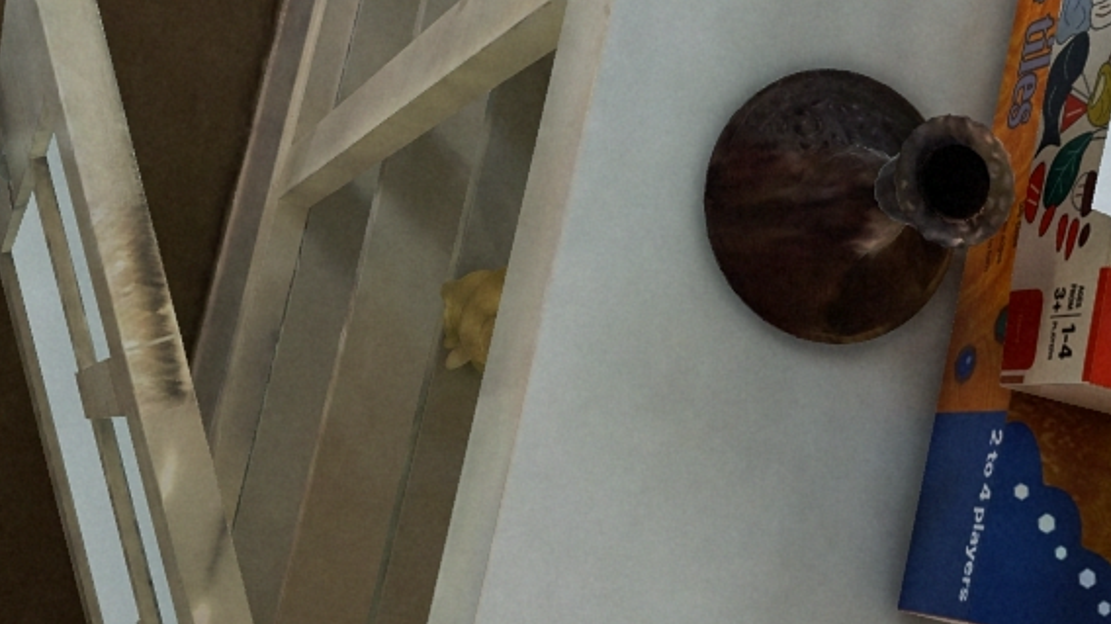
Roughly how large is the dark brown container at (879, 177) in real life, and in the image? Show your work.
True size ≈ 9.4 cm
Edges: (749, 97), (938, 287)
Size in the image = √((938 − 749)² + (287 − 97)²) = 268 px
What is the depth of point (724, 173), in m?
0.683
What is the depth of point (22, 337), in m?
1.491
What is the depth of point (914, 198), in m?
0.614
